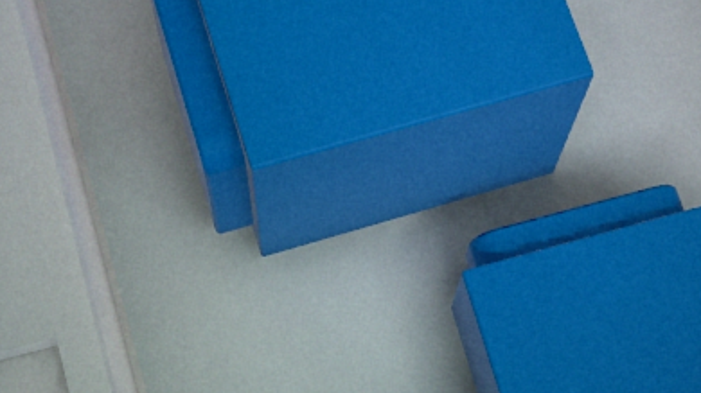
how far is the spot at pixel (599, 174) from the spot at pixel (115, 20) in real life
6.6 cm
Is the spot at pixel (286, 140) in front of the spot at pixel (543, 155), as seen from the camera? Yes or no?
yes
Can you tell me which is farther away, the spot at pixel (527, 338) or the spot at pixel (676, 112)?
the spot at pixel (676, 112)
Compute the depth of the spot at pixel (115, 20) in camera coordinates.
20.2 cm
In this picture, how far from the camera is the spot at pixel (599, 174)?
19.6 cm
Measure the spot at pixel (543, 155) to the spot at pixel (691, 135), straight line.
2.4 cm
How much distance separates the camera from the spot at pixel (691, 135)?
19.8 cm
